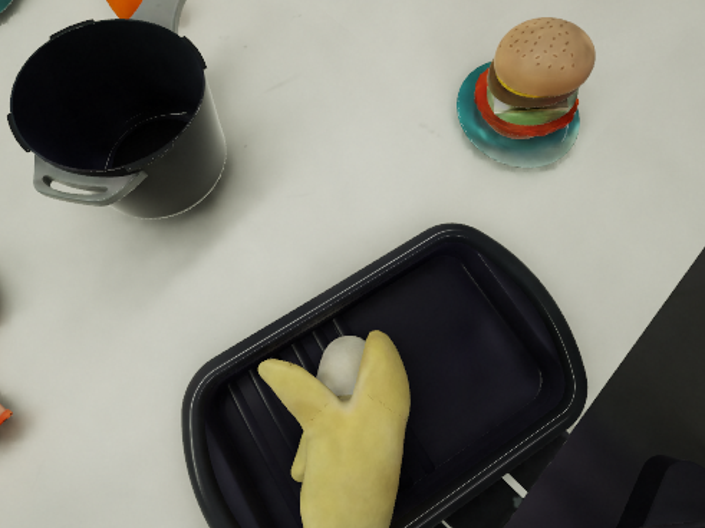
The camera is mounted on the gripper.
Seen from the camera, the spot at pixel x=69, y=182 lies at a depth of 8.4 inches.
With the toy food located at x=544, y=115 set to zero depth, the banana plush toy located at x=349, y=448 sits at -3.5 inches.
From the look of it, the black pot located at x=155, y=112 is 12.5 inches from the camera.
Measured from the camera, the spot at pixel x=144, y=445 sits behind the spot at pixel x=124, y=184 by 1.4 inches.
